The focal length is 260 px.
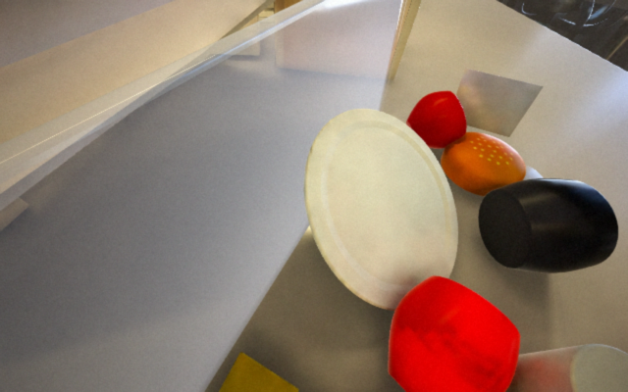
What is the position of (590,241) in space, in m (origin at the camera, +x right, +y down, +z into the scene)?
(0.132, 0.022, 0.123)

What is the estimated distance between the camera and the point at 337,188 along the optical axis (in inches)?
4.99

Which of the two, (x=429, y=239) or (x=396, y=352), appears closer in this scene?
(x=396, y=352)

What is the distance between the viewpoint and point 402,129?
0.540 ft

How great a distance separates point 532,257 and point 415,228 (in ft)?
0.19

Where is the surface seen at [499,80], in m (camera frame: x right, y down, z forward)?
(0.143, -0.089, 0.199)

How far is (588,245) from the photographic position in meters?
0.12

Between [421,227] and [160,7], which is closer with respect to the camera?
[160,7]

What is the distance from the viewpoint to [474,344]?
0.296 ft

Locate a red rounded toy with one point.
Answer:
(465,349)

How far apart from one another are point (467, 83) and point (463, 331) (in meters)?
0.20

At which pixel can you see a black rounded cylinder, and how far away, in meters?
(589, 235), 0.123 meters

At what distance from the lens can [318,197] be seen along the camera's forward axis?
11.9 cm

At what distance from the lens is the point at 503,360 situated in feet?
0.30

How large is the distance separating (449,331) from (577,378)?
0.121 feet

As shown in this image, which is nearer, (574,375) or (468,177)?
(574,375)

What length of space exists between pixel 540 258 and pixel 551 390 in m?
0.07

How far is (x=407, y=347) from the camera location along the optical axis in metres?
0.10

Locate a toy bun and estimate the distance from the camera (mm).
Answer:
[493,160], 187 mm

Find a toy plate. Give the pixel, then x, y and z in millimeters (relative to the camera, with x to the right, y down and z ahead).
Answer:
(385, 225), at (38, 16, 137)

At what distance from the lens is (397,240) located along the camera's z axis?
13.9cm
